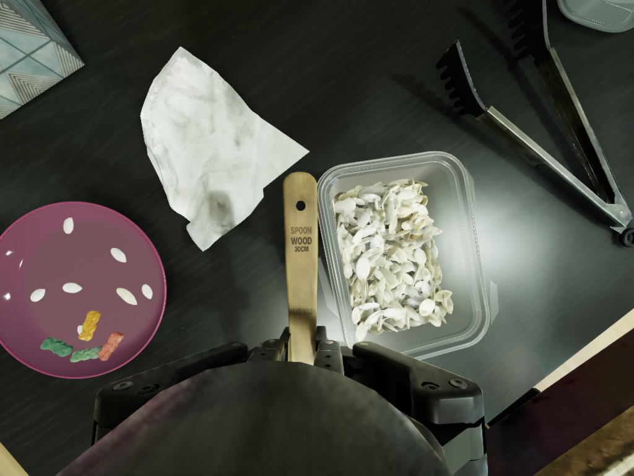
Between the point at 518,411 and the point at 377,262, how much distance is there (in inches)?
12.39

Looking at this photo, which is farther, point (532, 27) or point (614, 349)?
point (614, 349)

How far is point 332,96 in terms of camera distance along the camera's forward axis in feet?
0.85

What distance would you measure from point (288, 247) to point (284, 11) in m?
0.29

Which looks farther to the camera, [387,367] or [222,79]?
[222,79]

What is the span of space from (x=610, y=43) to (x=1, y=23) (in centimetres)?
62.7

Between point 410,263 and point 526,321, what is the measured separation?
0.17m

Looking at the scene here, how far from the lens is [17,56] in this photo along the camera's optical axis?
0.21m

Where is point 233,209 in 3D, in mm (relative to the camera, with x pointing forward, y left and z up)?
(237, 88, 31)

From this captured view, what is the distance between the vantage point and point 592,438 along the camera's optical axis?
0.804 feet

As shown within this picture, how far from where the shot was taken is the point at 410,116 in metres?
0.26

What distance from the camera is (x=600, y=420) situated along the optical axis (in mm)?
258

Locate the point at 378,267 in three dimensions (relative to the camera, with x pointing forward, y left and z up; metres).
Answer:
(0.240, -0.066, -0.032)

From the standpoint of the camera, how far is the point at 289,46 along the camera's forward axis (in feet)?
0.84

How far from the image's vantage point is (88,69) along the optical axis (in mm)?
249

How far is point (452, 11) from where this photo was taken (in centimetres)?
26.0

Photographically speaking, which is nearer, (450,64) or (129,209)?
(450,64)
